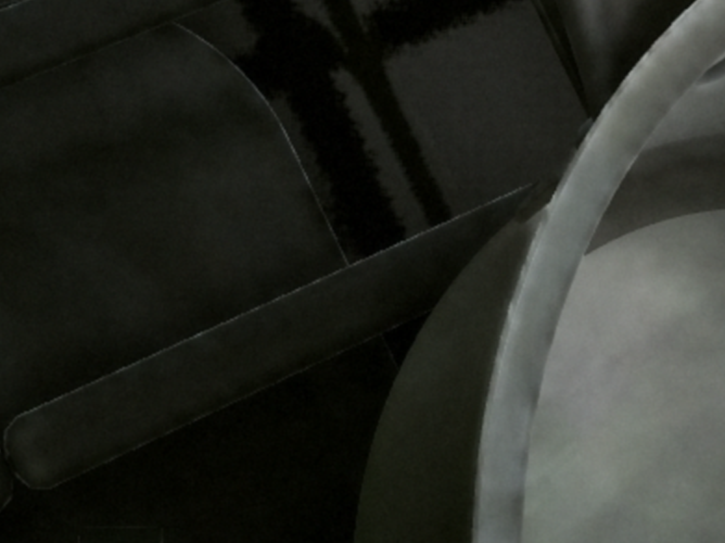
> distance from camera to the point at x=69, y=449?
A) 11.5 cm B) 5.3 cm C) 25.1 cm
C) 25.1 cm
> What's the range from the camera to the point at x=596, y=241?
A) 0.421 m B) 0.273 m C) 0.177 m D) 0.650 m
B) 0.273 m
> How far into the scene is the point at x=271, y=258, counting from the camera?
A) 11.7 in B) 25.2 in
A) 11.7 in
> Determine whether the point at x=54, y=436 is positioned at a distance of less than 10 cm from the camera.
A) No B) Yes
A) No
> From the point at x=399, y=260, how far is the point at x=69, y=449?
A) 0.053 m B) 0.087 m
A) 0.053 m
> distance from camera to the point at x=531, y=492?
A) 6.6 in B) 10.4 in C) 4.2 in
B) 10.4 in
